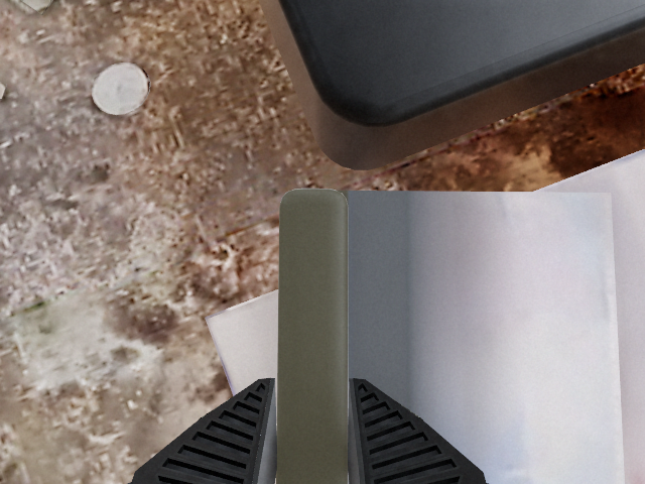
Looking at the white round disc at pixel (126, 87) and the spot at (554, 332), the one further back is the white round disc at pixel (126, 87).
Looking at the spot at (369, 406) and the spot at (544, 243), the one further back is the spot at (544, 243).
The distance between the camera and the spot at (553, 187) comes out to 179 mm.
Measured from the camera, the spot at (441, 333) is 168 mm away.
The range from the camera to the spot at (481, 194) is 173 mm.
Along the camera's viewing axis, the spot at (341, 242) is 167 mm out.
